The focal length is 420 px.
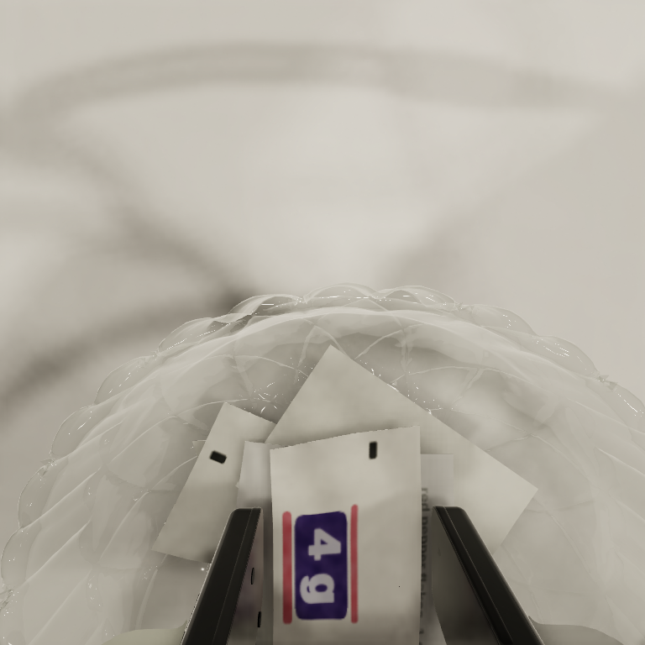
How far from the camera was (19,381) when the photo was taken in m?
0.124

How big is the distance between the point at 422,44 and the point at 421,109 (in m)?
0.016

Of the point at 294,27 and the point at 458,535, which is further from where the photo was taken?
the point at 294,27

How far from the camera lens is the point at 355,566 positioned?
0.094 meters

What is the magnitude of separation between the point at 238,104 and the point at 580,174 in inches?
3.76

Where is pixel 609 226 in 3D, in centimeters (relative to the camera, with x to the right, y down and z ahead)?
(8.0, -2.7, 11.8)

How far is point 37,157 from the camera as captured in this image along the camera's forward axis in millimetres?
116

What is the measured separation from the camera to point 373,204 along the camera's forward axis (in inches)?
4.62

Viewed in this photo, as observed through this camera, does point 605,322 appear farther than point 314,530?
Yes

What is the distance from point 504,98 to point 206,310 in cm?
10.0

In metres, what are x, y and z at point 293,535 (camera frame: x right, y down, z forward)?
(-0.007, 0.048, 0.095)

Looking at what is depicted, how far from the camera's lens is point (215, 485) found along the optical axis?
0.336 ft

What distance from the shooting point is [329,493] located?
9.4 centimetres

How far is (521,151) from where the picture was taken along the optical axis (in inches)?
4.54

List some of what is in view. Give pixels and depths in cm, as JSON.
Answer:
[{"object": "small packet", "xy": [323, 485], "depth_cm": 9.4}]

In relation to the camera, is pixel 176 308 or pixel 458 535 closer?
pixel 458 535

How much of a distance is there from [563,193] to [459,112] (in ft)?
0.119

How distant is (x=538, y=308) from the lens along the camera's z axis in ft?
0.396
